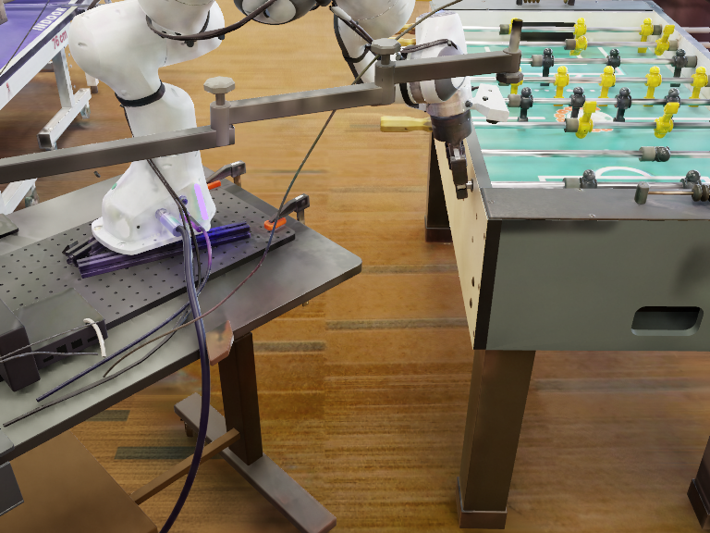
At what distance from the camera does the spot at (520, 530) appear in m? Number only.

1.81

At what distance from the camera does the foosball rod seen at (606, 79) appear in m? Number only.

1.98

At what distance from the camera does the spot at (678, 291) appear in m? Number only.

1.41

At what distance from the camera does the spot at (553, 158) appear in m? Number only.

1.78

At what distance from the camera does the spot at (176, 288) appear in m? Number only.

1.27

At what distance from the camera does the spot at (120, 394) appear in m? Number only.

1.09

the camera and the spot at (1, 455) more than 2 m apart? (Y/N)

N

